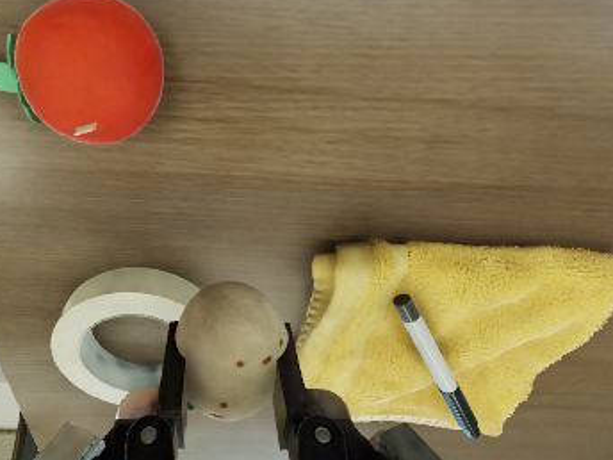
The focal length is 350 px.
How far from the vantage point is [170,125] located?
0.530 ft

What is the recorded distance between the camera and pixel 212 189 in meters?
0.184

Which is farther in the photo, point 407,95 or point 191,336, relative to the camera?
point 407,95

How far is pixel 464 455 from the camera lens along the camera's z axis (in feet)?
1.267

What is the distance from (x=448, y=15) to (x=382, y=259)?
0.113 meters

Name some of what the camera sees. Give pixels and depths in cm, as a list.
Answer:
- plush potato (236, 327): 10.3 cm
- marker (425, 339): 22.8 cm
- white masking tape roll (166, 298): 18.5 cm
- red plush toy tomato (91, 72): 10.0 cm

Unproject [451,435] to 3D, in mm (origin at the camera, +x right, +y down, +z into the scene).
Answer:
(122, 191, 363)

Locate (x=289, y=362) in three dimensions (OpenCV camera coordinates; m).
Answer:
(-0.008, 0.043, 0.114)

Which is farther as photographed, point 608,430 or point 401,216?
point 608,430

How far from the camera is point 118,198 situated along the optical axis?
0.566 ft

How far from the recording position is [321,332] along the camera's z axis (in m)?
0.237

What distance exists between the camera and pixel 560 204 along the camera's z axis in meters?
0.240

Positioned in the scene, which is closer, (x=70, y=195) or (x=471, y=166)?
(x=70, y=195)

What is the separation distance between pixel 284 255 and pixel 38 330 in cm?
18.4

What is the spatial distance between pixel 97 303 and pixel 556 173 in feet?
0.858

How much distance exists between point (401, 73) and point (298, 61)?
0.048 meters

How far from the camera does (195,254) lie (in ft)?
0.663

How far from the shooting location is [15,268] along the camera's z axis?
0.177 m
